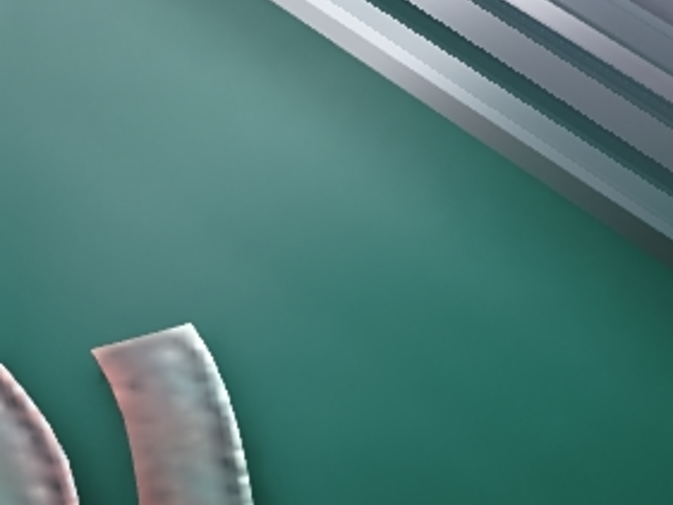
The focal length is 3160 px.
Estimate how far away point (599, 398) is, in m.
0.342
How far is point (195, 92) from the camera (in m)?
0.391
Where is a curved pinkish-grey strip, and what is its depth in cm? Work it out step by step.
Location: (209, 479)
Opposite edges: (132, 450), (234, 421)
Size in the image = sqrt((234 - 132)^2 + (450 - 421)^2) = 106 px
True size ≈ 1.1 cm
Distance = focal length * true size / size in the image = 3160 * 1.1 / 106 = 32.8 cm
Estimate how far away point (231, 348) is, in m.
0.348
